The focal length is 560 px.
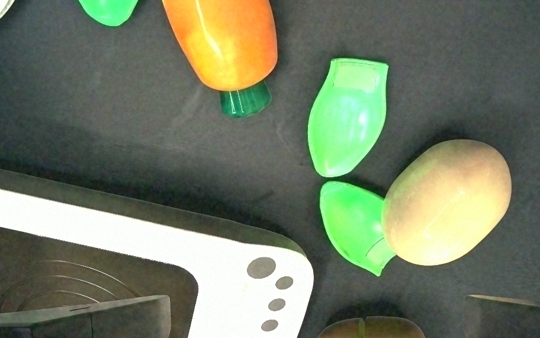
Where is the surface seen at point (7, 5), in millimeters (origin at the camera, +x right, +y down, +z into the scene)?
(-101, -63, 219)

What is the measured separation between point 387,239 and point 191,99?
0.105 meters

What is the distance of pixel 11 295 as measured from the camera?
0.268 m

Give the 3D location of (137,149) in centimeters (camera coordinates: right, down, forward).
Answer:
(-6.1, -0.9, 26.2)

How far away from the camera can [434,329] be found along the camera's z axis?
310mm

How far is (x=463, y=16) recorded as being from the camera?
0.722ft

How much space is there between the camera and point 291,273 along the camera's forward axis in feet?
0.855

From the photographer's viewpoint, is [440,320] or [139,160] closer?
[139,160]

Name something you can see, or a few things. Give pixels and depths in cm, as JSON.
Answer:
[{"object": "toy carrot", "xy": [227, 20], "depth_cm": 19.1}, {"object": "husk leaf", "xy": [336, 123], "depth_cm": 24.5}, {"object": "toy egg", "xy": [437, 200], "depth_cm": 22.0}]

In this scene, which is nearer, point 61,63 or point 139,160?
point 61,63

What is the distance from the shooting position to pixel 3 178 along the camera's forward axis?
24.6 cm

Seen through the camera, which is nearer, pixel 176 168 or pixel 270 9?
pixel 270 9

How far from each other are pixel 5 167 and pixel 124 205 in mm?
69

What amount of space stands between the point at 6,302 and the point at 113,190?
7.2 cm

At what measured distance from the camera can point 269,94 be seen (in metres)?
0.222

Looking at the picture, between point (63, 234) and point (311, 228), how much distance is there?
11.5 centimetres

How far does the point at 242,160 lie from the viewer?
0.857 feet

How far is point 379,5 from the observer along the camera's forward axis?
0.220 metres
